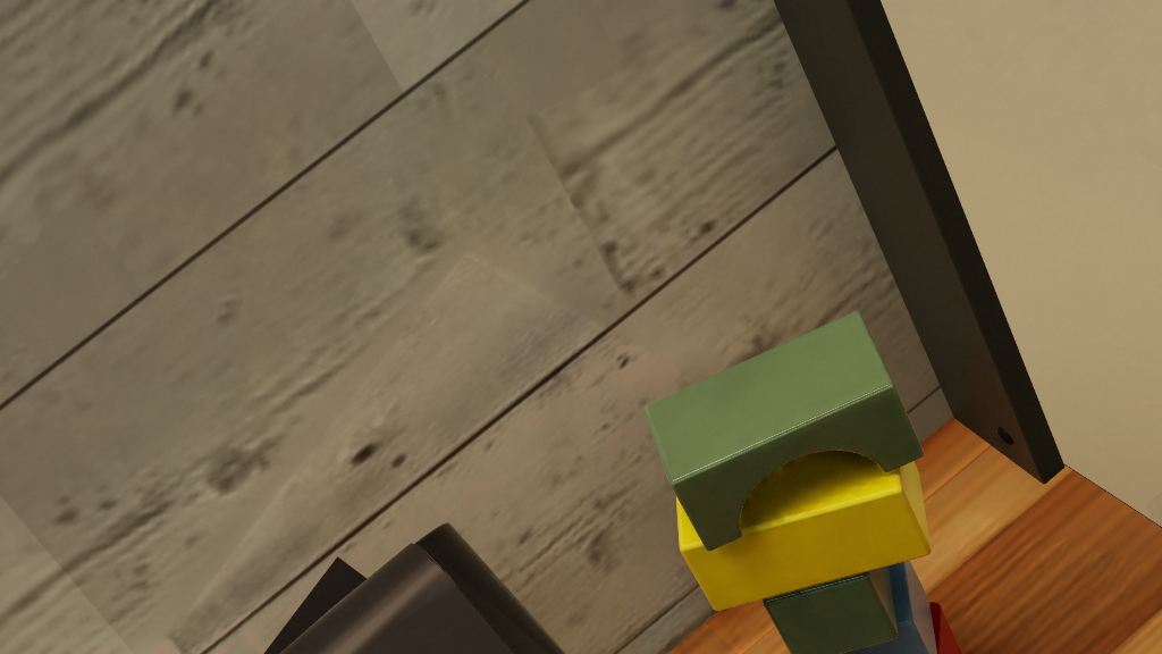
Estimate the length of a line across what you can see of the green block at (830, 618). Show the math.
True span ≈ 3.2 cm
Opposite edges: (778, 632), (892, 602)
Span in pixels = √((892 − 778)² + (632 − 602)²) = 118 px
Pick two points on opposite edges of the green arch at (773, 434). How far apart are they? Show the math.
True span ≈ 6.0 cm
Opposite edges: (669, 482), (892, 382)
Span in pixels = √((892 − 669)² + (482 − 382)²) = 244 px
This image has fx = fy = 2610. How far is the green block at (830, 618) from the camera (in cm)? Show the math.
Depth = focal length × true span ÷ span in pixels = 2610 × 3.2 ÷ 118 = 70.8 cm
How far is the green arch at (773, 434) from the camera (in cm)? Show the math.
Depth = focal length × true span ÷ span in pixels = 2610 × 6.0 ÷ 244 = 64.2 cm
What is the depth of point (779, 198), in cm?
74.2
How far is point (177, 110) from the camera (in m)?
0.624
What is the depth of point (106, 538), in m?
0.670
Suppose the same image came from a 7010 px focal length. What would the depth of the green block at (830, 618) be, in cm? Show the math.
Depth = focal length × true span ÷ span in pixels = 7010 × 3.2 ÷ 118 = 190.1 cm
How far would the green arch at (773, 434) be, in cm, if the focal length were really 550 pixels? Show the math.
Depth = focal length × true span ÷ span in pixels = 550 × 6.0 ÷ 244 = 13.5 cm
